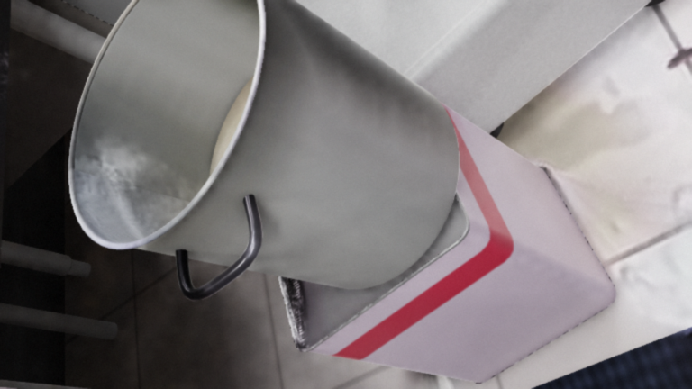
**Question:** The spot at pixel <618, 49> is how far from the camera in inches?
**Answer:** 41.3

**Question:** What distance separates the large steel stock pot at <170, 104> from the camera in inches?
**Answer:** 29.9

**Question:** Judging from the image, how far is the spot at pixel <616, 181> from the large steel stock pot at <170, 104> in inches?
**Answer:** 23.5

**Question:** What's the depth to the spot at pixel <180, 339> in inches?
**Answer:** 59.7

